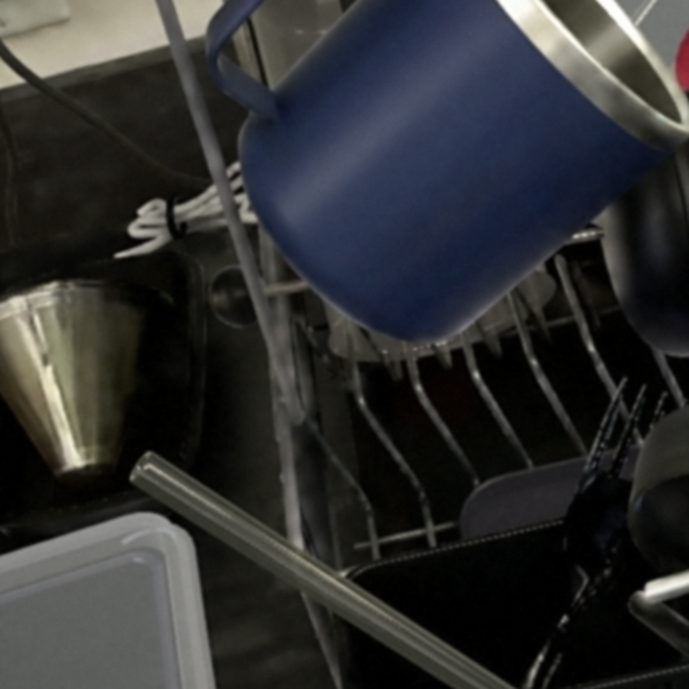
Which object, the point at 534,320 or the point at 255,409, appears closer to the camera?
the point at 534,320

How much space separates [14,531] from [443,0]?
0.415m

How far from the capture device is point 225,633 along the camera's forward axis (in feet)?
2.046

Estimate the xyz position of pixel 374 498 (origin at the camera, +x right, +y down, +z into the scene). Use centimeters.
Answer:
(1.3, 6.7, 60.4)

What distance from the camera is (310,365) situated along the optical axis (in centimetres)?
63.8

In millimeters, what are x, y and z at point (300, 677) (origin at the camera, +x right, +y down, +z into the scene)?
(-19, 142, 598)

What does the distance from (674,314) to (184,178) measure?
16.58 inches

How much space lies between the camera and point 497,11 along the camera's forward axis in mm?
335

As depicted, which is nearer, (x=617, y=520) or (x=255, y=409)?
(x=617, y=520)

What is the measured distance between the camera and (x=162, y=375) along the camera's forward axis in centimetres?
75.8

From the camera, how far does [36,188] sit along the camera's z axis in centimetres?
84.7

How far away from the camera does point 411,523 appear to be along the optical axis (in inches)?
24.74

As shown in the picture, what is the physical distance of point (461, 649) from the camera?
46.2 cm

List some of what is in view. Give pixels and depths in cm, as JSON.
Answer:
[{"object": "metal coffee filter cone", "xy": [89, 350], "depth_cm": 67.4}, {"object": "large dark blue mug", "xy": [482, 157], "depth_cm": 34.7}, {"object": "black fork", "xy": [586, 537], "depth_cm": 41.9}, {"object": "white coiled cord", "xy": [166, 217], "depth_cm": 82.0}, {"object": "translucent straw", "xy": [471, 685], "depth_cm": 42.4}]

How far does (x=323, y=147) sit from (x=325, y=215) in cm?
1.8

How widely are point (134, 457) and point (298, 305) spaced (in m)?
0.139

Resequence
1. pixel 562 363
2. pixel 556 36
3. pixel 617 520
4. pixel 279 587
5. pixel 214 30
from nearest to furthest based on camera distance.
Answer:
pixel 556 36 < pixel 214 30 < pixel 617 520 < pixel 279 587 < pixel 562 363

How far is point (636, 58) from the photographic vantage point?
405 millimetres
